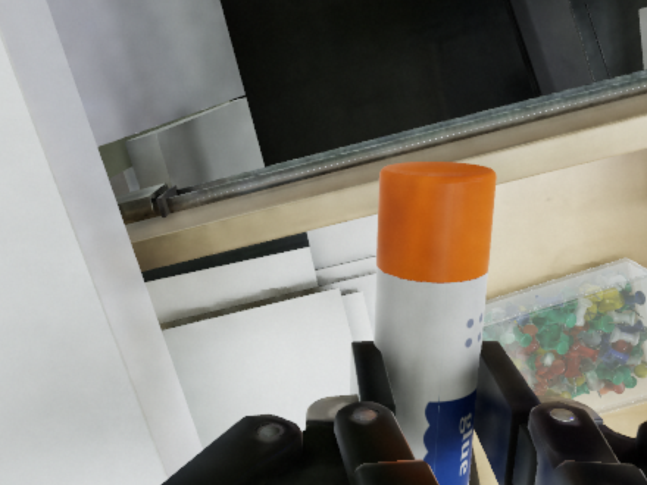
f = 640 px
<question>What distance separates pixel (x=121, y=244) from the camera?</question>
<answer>roughly 193 mm</answer>
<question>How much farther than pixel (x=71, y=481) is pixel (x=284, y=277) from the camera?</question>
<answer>roughly 133 mm</answer>
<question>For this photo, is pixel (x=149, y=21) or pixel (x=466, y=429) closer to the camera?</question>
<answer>pixel (x=466, y=429)</answer>
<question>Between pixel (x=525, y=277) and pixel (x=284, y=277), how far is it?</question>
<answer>roughly 125 mm</answer>
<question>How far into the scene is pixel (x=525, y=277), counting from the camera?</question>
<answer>roughly 333 mm</answer>
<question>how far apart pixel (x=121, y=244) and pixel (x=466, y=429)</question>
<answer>roughly 114 mm</answer>
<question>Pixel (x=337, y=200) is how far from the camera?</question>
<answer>roughly 236 mm</answer>
